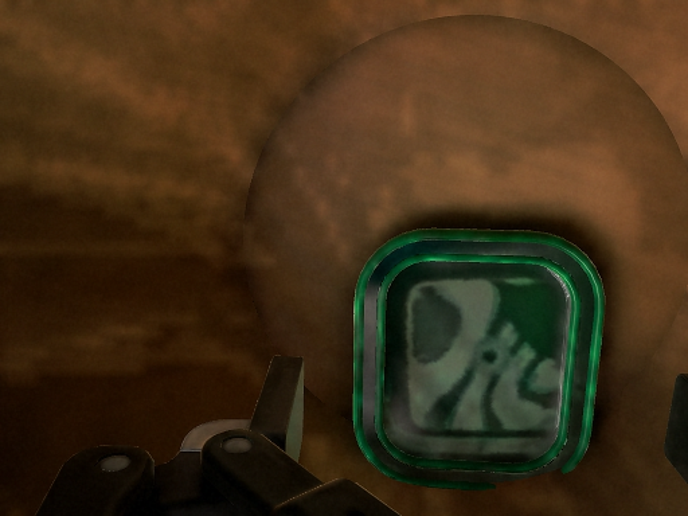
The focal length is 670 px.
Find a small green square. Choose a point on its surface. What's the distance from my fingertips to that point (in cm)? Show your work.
Where the fingertips would meet: pixel (474, 379), depth ~ 16.8 cm
Small green square: pixel (488, 316), depth ~ 21.4 cm
Ahead = object depth - fingertip depth = 21.4 - 16.8 = 4.6 cm
Right of the fingertips ~ 1.4 cm
Down from the fingertips ~ -1.2 cm
Distance = sqrt(ahead**2 + right**2 + down**2) = sqrt(4.6**2 + 1.4**2 + (-1.2)**2) = 5.0 cm
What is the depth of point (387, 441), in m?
0.226
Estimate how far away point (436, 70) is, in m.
0.201
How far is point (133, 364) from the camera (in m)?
0.196
